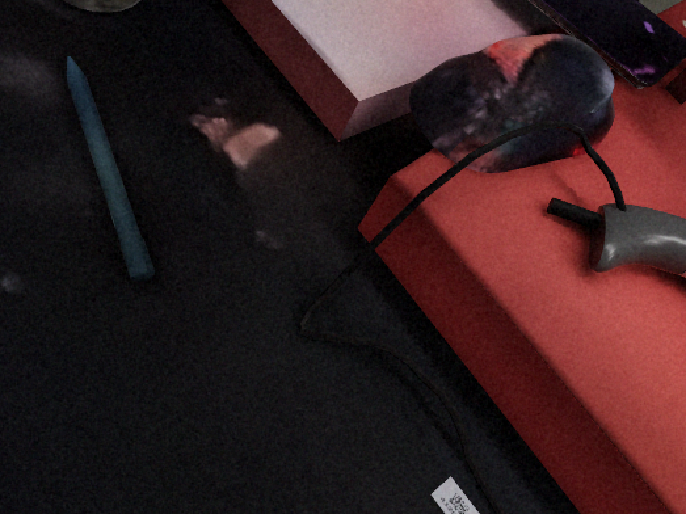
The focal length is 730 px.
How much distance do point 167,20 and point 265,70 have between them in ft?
0.21

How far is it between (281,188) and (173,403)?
0.13m

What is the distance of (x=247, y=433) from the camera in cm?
31.8

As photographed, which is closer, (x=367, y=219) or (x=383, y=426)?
(x=383, y=426)

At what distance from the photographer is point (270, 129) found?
0.41 m

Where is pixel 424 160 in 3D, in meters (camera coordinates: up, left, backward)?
(0.049, -0.041, -0.366)

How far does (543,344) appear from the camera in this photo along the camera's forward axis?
12.98 inches

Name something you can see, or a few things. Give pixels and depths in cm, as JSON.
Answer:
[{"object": "thin cord", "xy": [550, 123], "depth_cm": 34.6}, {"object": "blue pen", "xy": [141, 269], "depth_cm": 32.8}, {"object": "white label", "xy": [457, 512], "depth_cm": 33.0}]

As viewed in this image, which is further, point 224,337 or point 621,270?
point 621,270

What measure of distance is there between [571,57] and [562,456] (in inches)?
8.15

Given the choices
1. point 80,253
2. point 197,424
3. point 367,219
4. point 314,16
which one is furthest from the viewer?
point 314,16

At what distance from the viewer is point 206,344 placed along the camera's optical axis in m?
0.33

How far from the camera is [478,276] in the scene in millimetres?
340

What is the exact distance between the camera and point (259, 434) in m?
0.32

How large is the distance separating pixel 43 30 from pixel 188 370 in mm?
209

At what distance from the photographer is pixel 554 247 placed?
0.36 m

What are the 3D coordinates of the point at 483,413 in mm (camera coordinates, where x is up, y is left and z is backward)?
(-78, -70, -363)

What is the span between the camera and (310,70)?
0.41m
